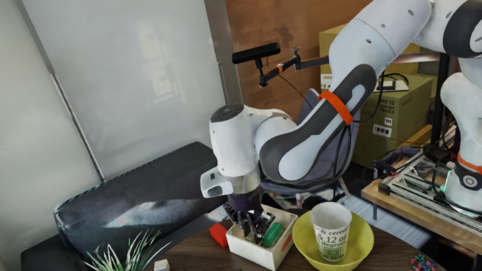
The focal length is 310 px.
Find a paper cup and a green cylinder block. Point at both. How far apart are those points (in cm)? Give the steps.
Paper cup: at (331, 221), depth ~ 72.2 cm
Green cylinder block: at (270, 236), depth ~ 75.6 cm
Difference across the image ~ 14.9 cm
Depth difference = 75.6 - 72.2 = 3.4 cm
Total distance = sqrt(difference across the image**2 + depth difference**2) = sqrt(14.9**2 + 3.4**2) = 15.3 cm
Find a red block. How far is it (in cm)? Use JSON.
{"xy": [221, 236], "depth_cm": 78.5}
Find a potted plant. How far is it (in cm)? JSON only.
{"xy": [139, 267], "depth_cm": 138.1}
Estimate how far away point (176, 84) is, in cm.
196.8
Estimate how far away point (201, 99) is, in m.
2.104
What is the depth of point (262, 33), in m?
2.268
